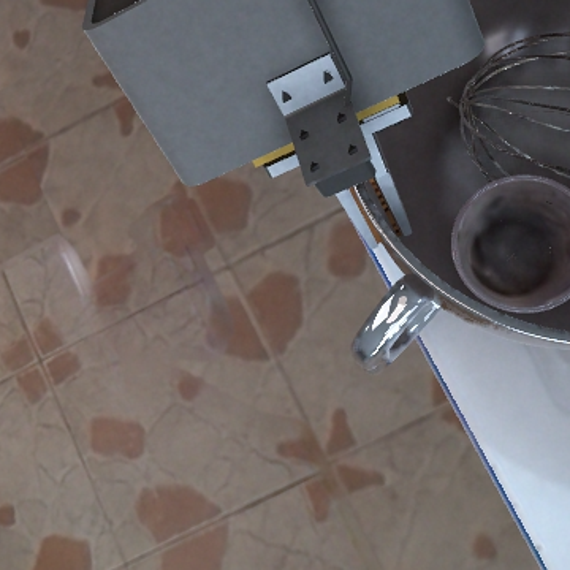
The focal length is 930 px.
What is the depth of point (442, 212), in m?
0.567
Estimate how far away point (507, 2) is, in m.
0.532
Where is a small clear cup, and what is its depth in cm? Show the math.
Location: (516, 247)
Opposite edges: (524, 174), (524, 313)
Size in the image = 313 - 174 = 139 px
Real size ≈ 7.2 cm
Depth = focal length · real size / size in the image = 930 · 7.2 / 139 = 48.2 cm
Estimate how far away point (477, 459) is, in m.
1.285
